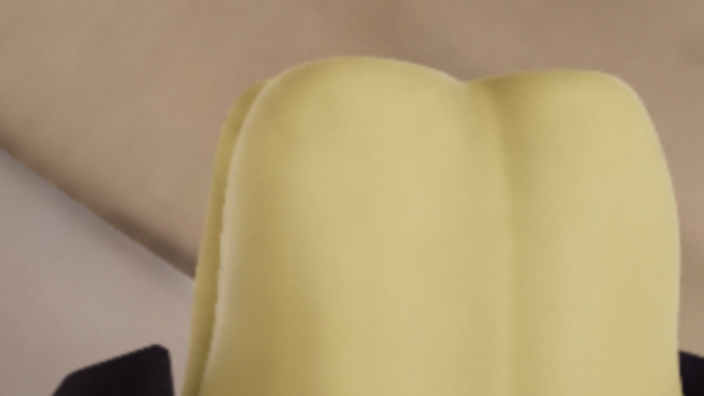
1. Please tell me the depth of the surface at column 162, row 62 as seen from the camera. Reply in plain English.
273 millimeters, roughly.
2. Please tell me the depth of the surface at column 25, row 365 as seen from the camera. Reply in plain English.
248 millimeters, roughly.
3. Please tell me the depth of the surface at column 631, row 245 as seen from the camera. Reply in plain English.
125 millimeters, roughly.
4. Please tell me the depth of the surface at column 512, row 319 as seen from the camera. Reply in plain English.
120 millimeters, roughly.
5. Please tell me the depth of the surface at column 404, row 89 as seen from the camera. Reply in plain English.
122 millimeters, roughly.
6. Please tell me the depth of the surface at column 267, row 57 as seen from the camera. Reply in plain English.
272 millimeters, roughly.
